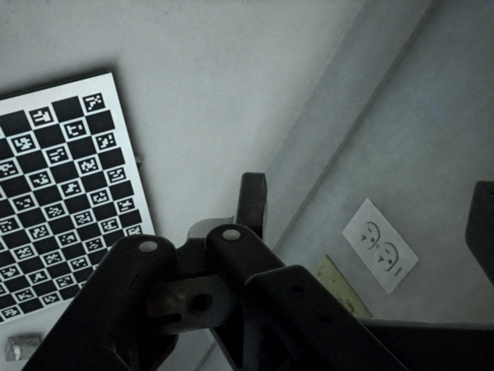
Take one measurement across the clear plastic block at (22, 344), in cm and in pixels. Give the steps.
Physical size ≈ 4.1 cm
Edge pixels: (21, 335), (24, 359)
Size in pixels = √((24 - 21)² + (359 - 335)²) = 24 px
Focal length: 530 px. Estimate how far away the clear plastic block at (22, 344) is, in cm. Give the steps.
Depth = focal length × physical size / size in pixels = 530 × 4.1 / 24 = 90.5 cm
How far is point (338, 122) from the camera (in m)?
0.750
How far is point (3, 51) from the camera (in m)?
0.560
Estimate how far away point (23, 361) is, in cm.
92.4
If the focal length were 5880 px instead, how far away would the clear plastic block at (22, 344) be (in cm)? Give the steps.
Depth = focal length × physical size / size in pixels = 5880 × 4.1 / 24 = 1004.5 cm
